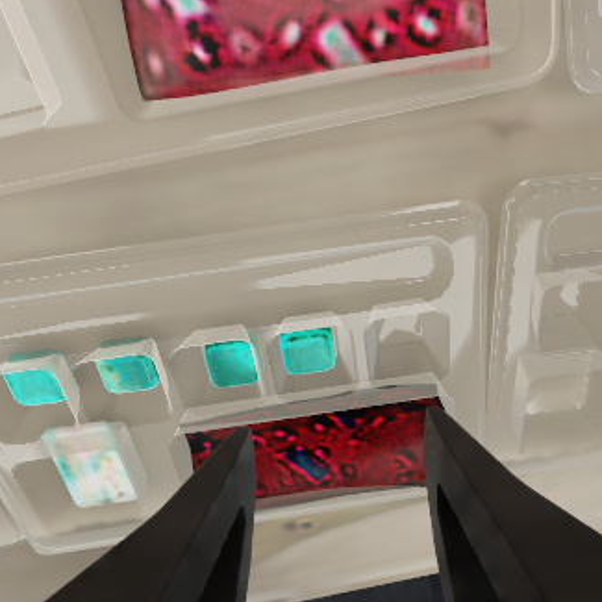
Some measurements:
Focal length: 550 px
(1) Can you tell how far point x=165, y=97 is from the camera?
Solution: 13 cm
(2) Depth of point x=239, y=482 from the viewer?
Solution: 10 cm
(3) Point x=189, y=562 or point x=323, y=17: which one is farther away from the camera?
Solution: point x=323, y=17
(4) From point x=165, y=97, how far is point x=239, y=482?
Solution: 9 cm
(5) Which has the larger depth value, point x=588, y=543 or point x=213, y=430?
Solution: point x=213, y=430
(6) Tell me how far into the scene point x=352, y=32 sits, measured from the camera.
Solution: 12 cm
